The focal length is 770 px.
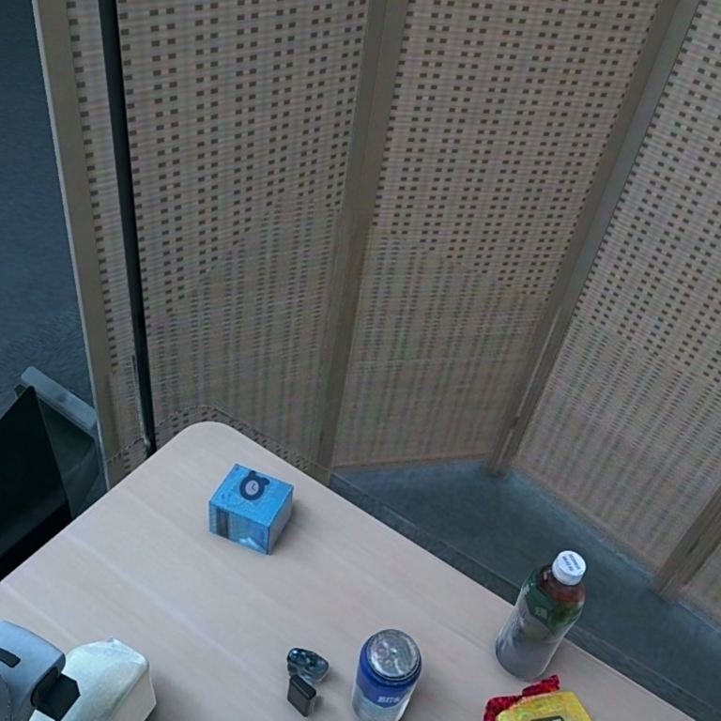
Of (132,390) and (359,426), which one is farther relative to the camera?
(359,426)

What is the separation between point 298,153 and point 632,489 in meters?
1.094

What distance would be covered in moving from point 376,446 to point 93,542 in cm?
99.4

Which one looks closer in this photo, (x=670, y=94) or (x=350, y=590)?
(x=350, y=590)

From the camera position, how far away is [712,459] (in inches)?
62.25

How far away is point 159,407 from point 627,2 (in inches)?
41.22

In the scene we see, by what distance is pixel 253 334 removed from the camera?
143.8cm

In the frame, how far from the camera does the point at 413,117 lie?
51.15 inches

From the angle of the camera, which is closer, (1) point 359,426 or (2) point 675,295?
(2) point 675,295

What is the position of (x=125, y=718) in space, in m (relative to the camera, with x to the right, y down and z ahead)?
(-0.229, 0.348, 0.746)

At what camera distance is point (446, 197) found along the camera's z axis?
1423 mm

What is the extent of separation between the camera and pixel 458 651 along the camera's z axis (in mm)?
926

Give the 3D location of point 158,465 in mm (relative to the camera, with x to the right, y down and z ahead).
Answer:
(-283, 146, 1072)

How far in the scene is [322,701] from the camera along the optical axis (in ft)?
2.825

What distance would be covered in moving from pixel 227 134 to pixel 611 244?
804 mm

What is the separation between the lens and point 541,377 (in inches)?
70.69

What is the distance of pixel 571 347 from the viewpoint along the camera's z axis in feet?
5.584
